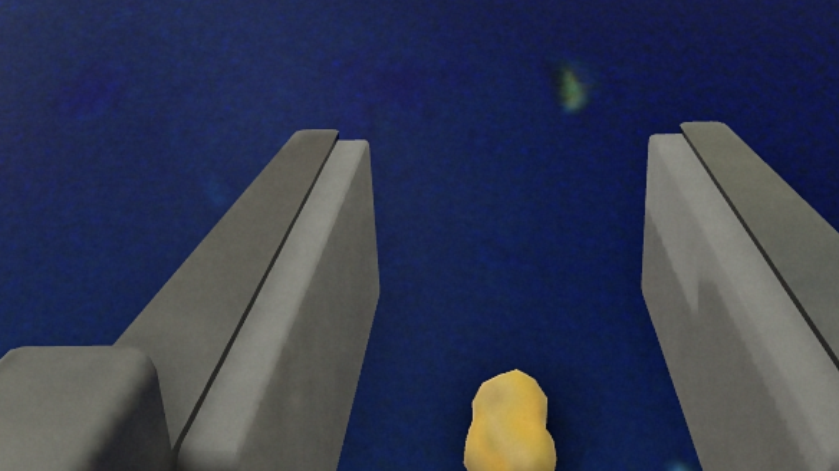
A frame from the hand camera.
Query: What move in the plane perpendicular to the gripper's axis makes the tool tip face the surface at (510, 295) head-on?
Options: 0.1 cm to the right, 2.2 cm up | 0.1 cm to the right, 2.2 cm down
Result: 0.1 cm to the right, 2.2 cm down
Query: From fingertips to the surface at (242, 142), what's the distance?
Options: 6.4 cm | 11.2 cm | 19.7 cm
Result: 6.4 cm
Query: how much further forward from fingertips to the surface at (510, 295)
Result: 2.3 cm.
